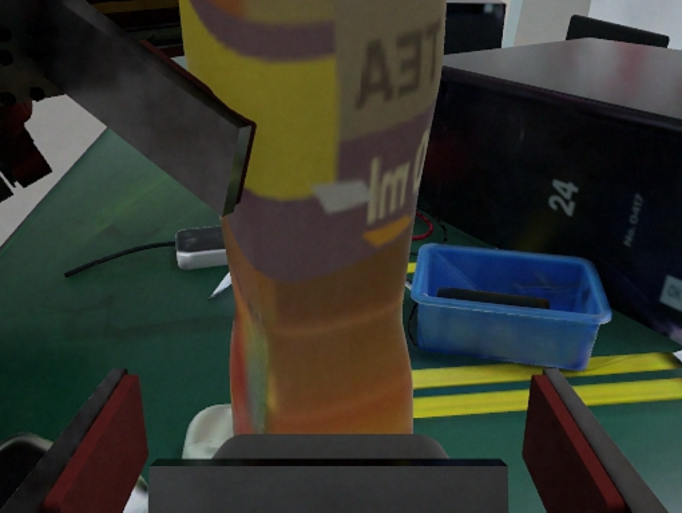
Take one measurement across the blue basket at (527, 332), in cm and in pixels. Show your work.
Real span ≈ 14.7 cm
Edges: (410, 292), (610, 317)
Apparent span = √((610 − 410)² + (317 − 292)²) = 202 px
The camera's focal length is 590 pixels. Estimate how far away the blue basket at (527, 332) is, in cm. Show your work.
Depth = focal length × real span ÷ apparent span = 590 × 14.7 ÷ 202 = 42.9 cm
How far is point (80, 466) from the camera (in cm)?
10.8
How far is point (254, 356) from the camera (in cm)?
17.8
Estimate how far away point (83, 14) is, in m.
0.14
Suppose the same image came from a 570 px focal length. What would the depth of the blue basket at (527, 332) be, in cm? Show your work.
Depth = focal length × real span ÷ apparent span = 570 × 14.7 ÷ 202 = 41.5 cm
